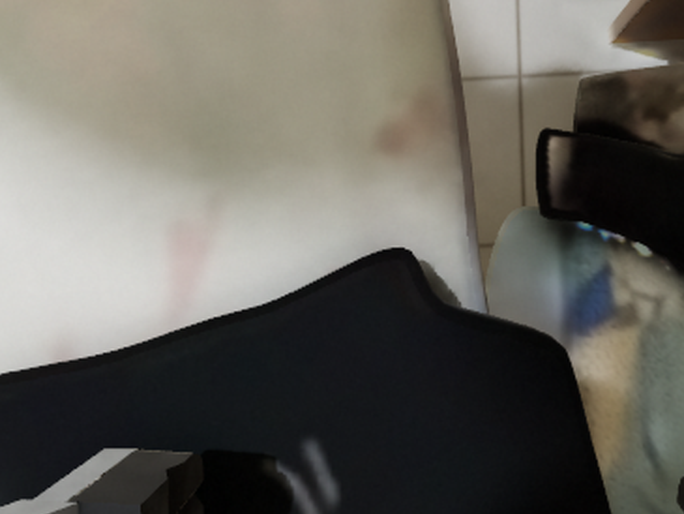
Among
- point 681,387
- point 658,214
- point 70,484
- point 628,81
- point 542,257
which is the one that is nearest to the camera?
point 70,484

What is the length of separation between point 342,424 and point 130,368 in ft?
0.167

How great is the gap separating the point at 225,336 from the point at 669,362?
166mm

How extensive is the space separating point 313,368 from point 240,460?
22 millimetres

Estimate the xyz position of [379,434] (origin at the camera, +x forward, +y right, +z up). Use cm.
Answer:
(9.6, 0.8, -3.3)

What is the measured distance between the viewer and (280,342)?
0.361ft

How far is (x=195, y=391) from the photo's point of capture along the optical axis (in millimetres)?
113

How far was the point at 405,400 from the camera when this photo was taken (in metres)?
0.095

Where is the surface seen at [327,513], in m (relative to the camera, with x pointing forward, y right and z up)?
(0.095, -0.002, -0.046)

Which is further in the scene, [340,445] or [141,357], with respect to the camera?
[141,357]

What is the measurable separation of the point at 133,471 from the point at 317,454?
31 millimetres

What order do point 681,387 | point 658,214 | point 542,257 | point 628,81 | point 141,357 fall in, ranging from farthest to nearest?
point 628,81
point 542,257
point 658,214
point 681,387
point 141,357

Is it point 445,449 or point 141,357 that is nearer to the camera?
point 445,449

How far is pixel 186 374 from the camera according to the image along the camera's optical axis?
116mm

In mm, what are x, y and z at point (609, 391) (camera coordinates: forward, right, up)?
(189, 108, -54)

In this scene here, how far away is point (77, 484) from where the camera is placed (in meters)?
0.079

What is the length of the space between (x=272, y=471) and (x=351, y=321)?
31 mm

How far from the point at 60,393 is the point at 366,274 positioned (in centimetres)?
7.2

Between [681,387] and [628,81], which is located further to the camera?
[628,81]

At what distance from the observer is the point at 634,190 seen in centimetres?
21.8

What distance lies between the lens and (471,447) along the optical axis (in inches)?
3.58

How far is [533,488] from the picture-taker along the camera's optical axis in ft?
0.294

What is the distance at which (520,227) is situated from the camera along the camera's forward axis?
10.16 inches
